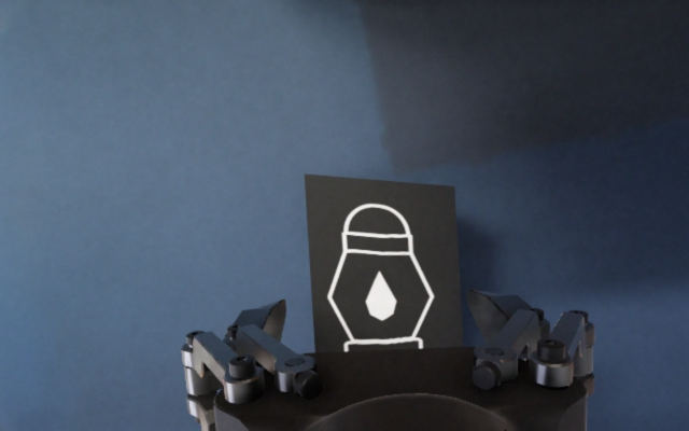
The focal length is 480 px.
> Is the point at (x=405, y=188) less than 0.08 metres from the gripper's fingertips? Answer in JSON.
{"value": true}
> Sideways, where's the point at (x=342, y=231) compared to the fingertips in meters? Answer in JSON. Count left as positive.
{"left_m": 0.016}
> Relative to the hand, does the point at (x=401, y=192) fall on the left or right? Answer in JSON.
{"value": "right"}
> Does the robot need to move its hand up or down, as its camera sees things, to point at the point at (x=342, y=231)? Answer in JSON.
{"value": "up"}
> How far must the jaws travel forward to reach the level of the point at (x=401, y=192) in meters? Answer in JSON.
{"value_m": 0.007}
